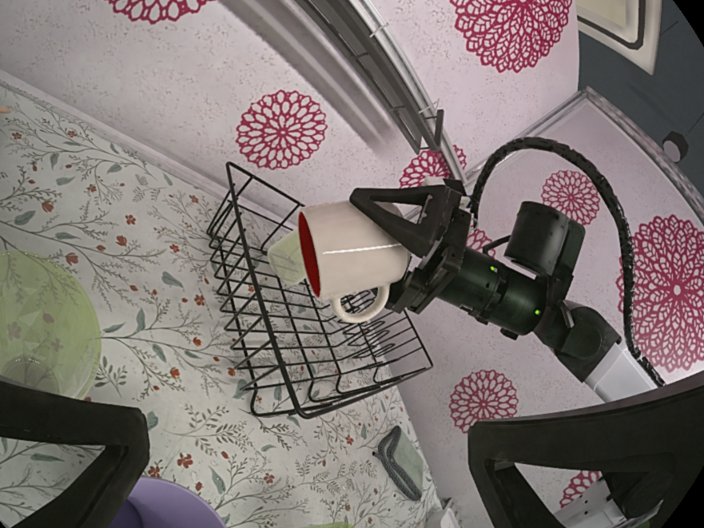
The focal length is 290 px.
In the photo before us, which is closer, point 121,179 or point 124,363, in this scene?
point 124,363

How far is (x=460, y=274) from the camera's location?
241 mm

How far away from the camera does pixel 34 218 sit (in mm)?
173

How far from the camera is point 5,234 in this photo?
5.34 inches

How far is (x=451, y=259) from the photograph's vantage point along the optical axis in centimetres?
21.4

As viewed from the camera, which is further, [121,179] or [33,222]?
[121,179]

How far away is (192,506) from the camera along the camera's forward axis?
0.350ft

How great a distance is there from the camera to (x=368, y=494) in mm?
363

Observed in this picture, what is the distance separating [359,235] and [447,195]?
7.9cm

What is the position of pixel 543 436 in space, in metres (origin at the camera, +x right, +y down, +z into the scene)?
(0.036, 0.032, 0.039)

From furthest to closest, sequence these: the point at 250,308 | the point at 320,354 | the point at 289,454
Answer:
the point at 320,354 > the point at 250,308 > the point at 289,454

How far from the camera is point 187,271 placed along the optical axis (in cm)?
34.6

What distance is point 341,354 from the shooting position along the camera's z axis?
0.553 metres

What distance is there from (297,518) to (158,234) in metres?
0.403

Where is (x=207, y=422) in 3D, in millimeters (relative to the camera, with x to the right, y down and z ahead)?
(-149, 169, 251)

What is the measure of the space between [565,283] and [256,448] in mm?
364

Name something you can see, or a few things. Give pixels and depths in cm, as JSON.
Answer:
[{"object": "white cup", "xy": [330, 238], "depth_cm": 22.0}, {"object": "grey green cloth", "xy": [408, 475], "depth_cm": 44.0}, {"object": "black dish rack", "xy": [299, 410], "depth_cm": 21.6}]

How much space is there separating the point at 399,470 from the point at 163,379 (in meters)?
0.430
